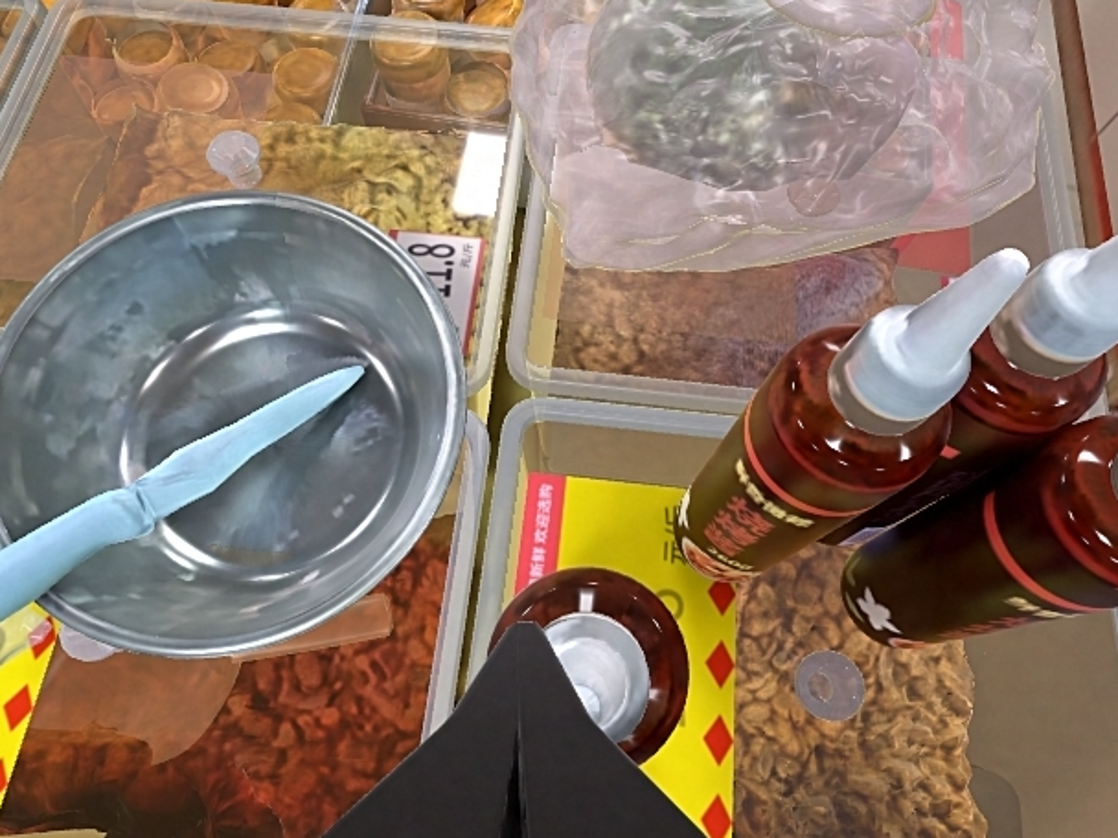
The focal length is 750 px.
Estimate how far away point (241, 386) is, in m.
0.362
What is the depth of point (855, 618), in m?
0.325
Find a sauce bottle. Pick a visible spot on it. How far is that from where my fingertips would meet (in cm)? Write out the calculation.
Where the fingertips would meet: pixel (524, 656), depth ≈ 11.5 cm
Sauce bottle: pixel (964, 574), depth ≈ 24.1 cm
Ahead = object depth - fingertip depth = 24.1 - 11.5 = 12.6 cm
Right of the fingertips ≈ 13.7 cm
Down from the fingertips ≈ 1.0 cm
Total distance = √(ahead² + right² + down²) = √(12.6² + 13.7² + 1.0²) = 18.6 cm
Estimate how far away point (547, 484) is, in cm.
35.4
